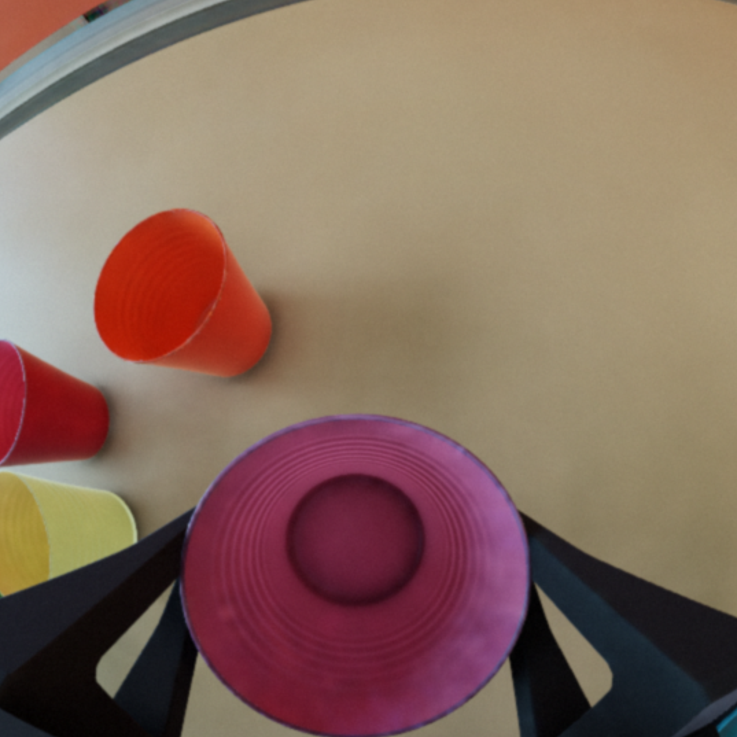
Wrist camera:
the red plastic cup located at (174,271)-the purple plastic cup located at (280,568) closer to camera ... The purple plastic cup.
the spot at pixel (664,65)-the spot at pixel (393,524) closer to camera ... The spot at pixel (393,524).
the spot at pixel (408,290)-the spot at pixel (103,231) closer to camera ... The spot at pixel (408,290).
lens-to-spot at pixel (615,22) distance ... 0.27m.
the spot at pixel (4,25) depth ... 0.26m.
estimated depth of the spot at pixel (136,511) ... 0.24m.
